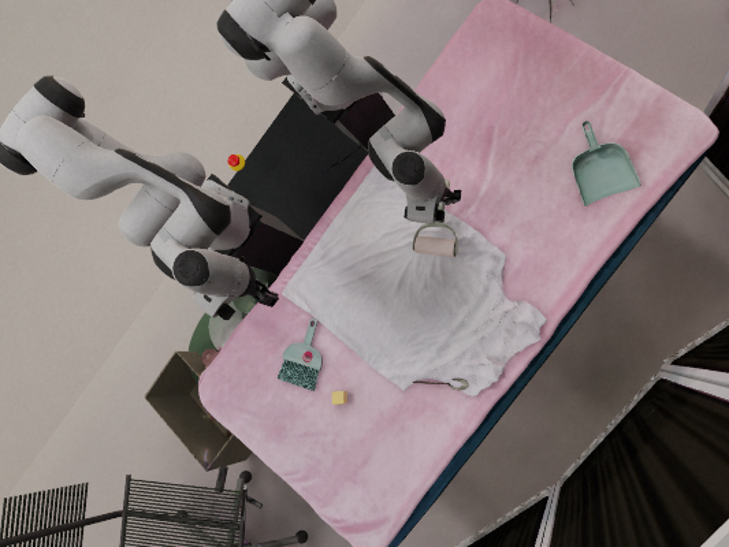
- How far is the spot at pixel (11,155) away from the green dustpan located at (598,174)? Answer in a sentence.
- The distance is about 133 cm.
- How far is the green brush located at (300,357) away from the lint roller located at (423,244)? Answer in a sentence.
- The distance is about 47 cm.
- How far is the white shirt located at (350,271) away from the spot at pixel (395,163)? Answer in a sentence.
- The distance is about 51 cm.
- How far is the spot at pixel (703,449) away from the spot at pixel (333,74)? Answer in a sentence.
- The distance is about 90 cm.
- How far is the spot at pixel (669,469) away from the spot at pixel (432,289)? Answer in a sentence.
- The distance is about 84 cm.
